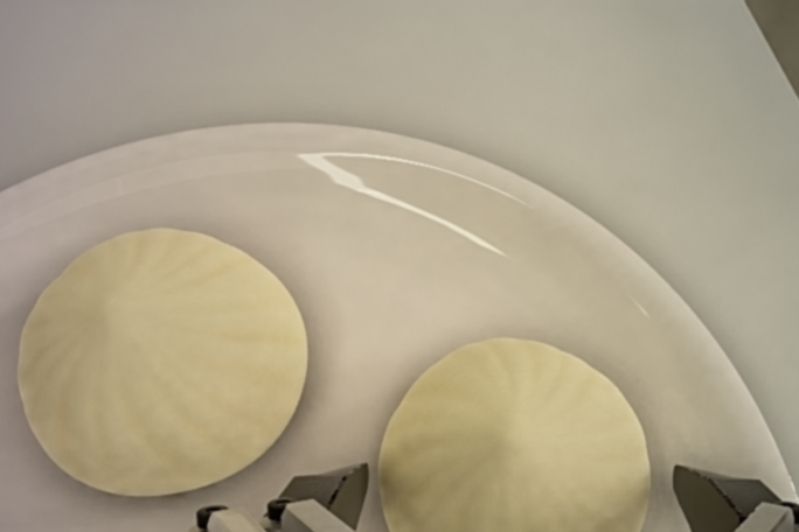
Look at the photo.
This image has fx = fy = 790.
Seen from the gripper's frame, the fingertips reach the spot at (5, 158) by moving 18.9 cm to the left, 9.6 cm up and 7.6 cm forward.
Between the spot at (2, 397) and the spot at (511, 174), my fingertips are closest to the spot at (511, 174).
